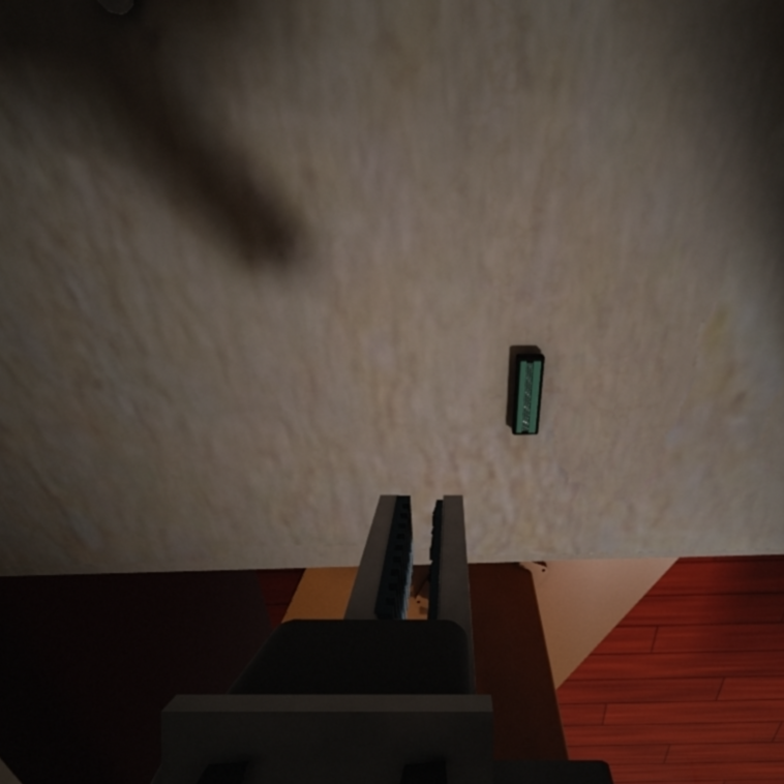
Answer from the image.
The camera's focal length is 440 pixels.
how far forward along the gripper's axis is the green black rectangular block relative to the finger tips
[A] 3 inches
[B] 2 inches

[A] 3 inches

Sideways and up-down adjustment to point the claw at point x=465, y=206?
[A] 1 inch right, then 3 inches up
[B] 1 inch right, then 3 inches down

[A] 1 inch right, then 3 inches up

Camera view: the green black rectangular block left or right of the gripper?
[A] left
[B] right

[B] right

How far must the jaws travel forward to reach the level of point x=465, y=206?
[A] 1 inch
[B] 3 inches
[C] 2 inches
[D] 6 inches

[B] 3 inches

